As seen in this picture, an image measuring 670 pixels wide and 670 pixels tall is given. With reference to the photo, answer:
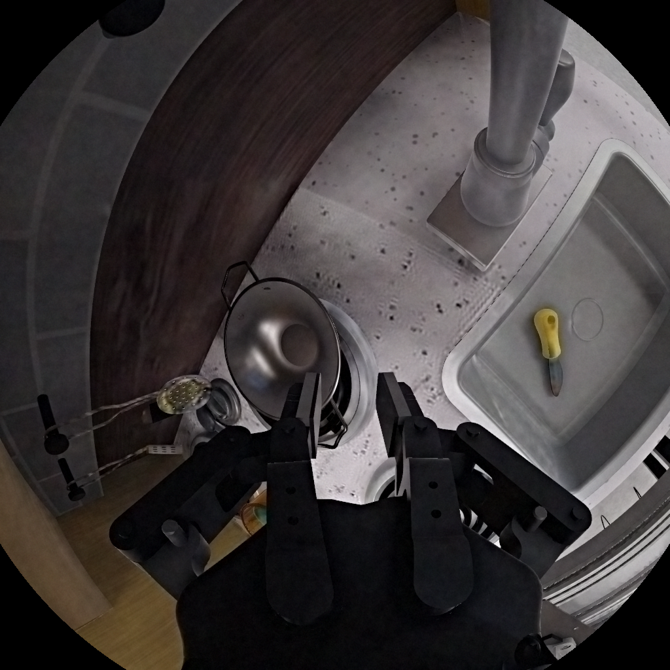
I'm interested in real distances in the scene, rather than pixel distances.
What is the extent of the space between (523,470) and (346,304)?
0.162 meters

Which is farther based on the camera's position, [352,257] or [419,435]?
[352,257]

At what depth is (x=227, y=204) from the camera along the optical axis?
16.7 centimetres

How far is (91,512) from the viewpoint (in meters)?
0.189

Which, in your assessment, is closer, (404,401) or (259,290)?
(404,401)

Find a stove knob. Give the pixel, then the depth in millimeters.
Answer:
(224, 407), 264 millimeters

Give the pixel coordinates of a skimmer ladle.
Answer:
(202, 385)

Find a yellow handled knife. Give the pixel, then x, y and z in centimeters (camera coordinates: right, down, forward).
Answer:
(547, 327), at (17.6, -0.6, 17.7)

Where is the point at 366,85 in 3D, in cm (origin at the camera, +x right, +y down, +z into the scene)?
(2.5, -20.5, 15.5)

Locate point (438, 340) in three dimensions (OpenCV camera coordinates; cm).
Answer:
(7.0, 0.4, 17.7)

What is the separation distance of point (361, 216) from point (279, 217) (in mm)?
76

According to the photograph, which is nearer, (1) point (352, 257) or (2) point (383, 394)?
(2) point (383, 394)

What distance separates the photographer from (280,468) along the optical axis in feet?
0.213

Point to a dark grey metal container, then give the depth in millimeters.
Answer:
(295, 328), 200 millimeters

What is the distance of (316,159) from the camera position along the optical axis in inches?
7.68

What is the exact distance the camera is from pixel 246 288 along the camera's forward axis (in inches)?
6.99

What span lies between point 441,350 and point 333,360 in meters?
0.075

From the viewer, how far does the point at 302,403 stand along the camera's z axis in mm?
103

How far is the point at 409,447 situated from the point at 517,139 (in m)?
0.112

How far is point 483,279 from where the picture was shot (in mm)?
158

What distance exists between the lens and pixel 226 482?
0.084 m

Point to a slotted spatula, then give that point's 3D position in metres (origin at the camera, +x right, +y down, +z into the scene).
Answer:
(159,449), at (-0.175, 0.114, 0.214)

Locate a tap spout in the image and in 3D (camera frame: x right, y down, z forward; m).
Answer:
(520, 116), at (0.056, -0.066, 0.049)
